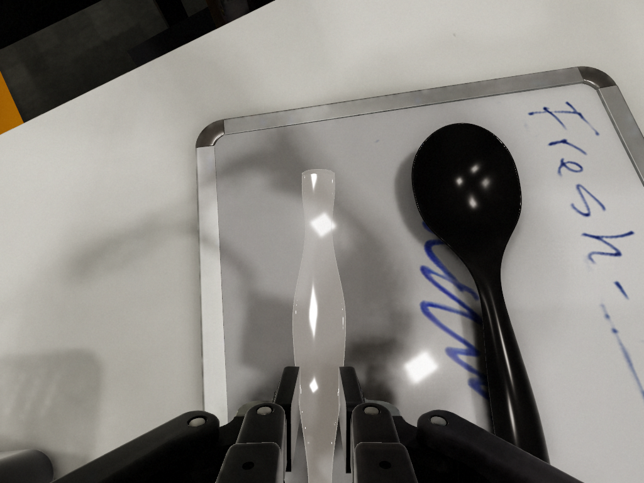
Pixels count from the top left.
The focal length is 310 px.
Q1. What's the depth of the clear spoon at x=319, y=291 in this frame? (Unit: cm) A rough figure will do. Answer in JSON.
A1. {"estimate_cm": 15}

Q2. Determine the distance from the black spoon at x=459, y=158 to the clear spoon at x=319, y=291. (Unit: cm) A rough figure will do. Answer in JSON.
A2. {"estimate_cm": 11}

Q3. What's the camera depth reading for the black spoon at x=459, y=158? (Unit: cm) A rough figure will do. Answer in JSON.
A3. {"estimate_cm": 18}

Q4. Could you work out the distance between the spot at x=117, y=312 and the spot at x=279, y=331? (Unit: cm) A rough figure will do. Answer in JSON.
A4. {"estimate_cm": 10}

